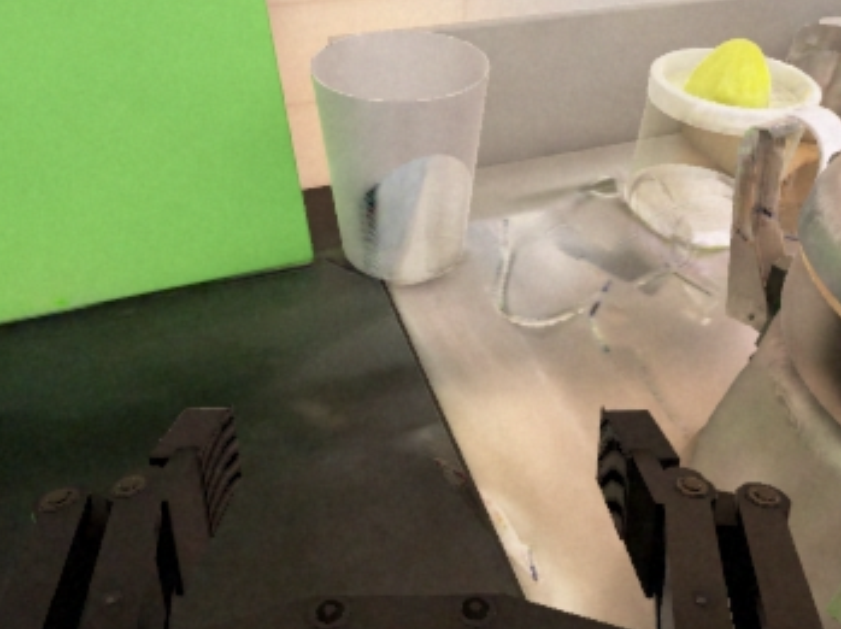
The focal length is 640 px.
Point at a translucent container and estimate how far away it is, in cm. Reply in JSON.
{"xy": [437, 83], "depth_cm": 60.4}
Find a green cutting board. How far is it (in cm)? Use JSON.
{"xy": [39, 87], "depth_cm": 51.9}
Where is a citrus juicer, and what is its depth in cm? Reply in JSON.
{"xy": [697, 78], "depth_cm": 61.7}
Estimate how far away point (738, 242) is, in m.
0.388
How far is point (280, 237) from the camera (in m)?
0.608
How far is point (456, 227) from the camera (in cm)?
58.9
